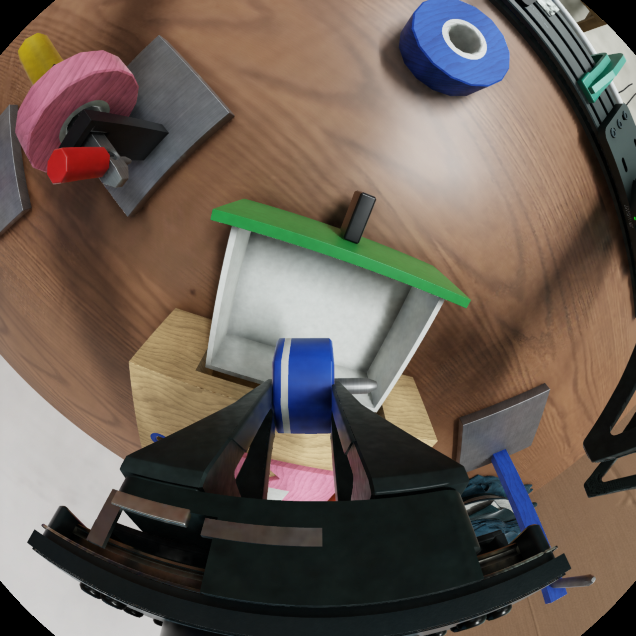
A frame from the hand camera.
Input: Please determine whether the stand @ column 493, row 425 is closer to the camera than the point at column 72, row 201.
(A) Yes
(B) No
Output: B
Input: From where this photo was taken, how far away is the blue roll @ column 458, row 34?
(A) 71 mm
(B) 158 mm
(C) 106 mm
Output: C
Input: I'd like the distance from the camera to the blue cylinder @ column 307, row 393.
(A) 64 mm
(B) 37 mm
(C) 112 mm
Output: C
